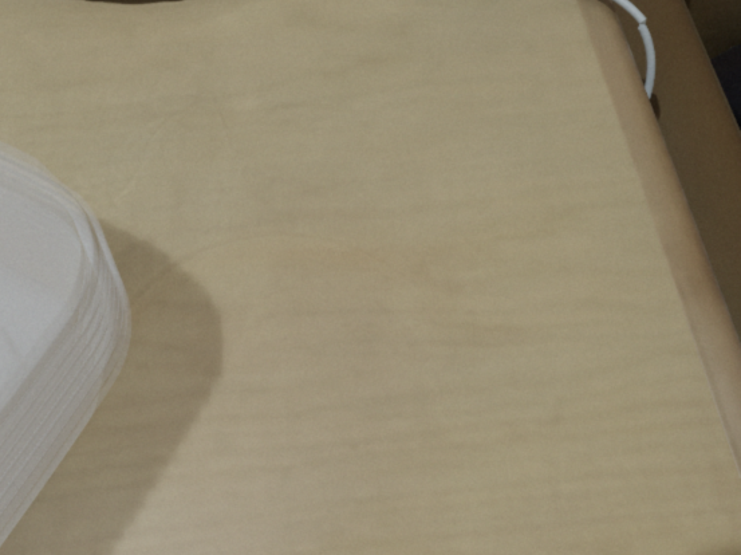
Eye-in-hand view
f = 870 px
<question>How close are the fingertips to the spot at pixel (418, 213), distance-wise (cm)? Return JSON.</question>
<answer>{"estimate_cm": 32.7}</answer>
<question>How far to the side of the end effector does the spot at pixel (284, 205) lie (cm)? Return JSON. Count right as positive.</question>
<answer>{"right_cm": -2.6}</answer>
